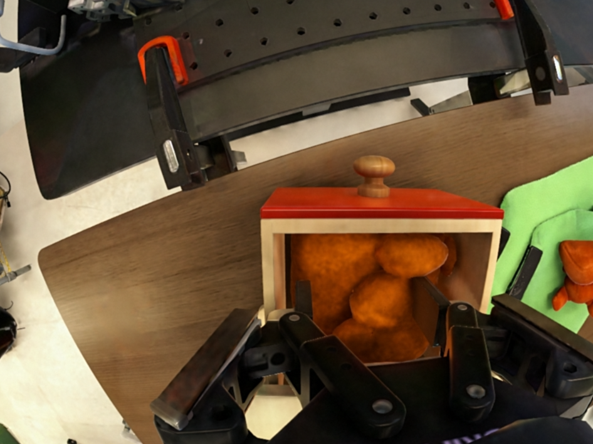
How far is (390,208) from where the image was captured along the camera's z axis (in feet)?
0.438

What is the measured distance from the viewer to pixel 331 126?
2.965ft

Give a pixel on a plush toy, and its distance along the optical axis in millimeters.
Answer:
(583, 267), 192 millimeters

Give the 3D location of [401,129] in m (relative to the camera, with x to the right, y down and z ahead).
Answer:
(0.076, -0.067, 0.217)

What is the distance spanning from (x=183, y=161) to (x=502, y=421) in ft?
0.607

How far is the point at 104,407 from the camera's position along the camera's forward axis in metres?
1.154

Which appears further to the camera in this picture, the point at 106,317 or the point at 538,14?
the point at 106,317

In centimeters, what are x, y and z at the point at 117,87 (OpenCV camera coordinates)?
(-13.8, -10.4, 20.7)

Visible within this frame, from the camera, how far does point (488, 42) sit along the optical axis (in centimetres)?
19.1

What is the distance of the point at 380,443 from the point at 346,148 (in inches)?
7.56

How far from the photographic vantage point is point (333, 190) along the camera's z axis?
19.8 centimetres

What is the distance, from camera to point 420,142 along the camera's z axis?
21.9cm

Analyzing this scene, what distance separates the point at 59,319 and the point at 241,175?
4.460 feet

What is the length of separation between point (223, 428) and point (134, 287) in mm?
221

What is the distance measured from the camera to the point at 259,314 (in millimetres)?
238

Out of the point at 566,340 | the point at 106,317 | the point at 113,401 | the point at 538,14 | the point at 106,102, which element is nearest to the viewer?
the point at 566,340

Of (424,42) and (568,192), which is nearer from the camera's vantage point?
(424,42)

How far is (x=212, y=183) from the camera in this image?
229mm
